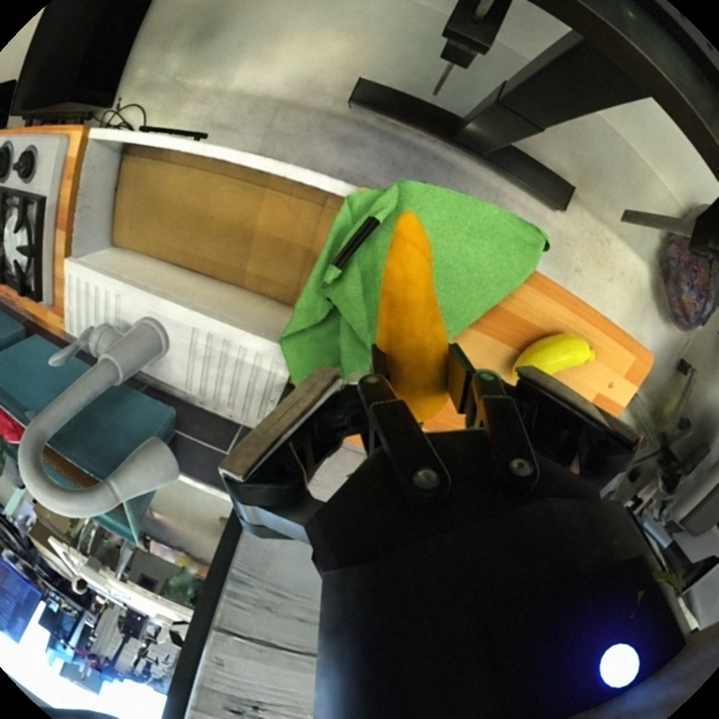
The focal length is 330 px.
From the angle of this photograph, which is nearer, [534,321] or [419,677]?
[419,677]

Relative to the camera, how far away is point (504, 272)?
251mm

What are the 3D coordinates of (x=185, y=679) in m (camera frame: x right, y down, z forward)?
(-0.087, 0.160, 0.089)

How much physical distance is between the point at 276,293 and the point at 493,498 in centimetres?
36.1

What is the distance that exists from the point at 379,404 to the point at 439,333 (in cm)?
6.4

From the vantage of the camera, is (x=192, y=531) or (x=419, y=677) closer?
(x=419, y=677)

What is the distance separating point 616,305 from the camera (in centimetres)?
81.4

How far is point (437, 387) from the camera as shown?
156 mm

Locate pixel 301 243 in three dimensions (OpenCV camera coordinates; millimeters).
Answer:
(-64, -128, 343)

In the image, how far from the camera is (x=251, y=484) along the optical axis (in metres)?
0.077

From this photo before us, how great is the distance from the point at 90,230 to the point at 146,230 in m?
0.081

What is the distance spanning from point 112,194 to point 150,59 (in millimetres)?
775

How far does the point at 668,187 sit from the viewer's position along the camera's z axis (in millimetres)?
606

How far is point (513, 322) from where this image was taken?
0.921 feet

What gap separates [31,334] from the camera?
0.289 m

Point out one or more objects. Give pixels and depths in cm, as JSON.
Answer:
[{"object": "grey faucet", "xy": [102, 498], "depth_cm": 15.1}, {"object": "orange toy vegetable", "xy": [424, 337], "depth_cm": 14.8}, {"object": "faucet handle", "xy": [90, 334], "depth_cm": 25.4}]

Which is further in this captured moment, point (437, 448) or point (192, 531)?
point (192, 531)

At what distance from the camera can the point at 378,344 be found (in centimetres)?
16.0
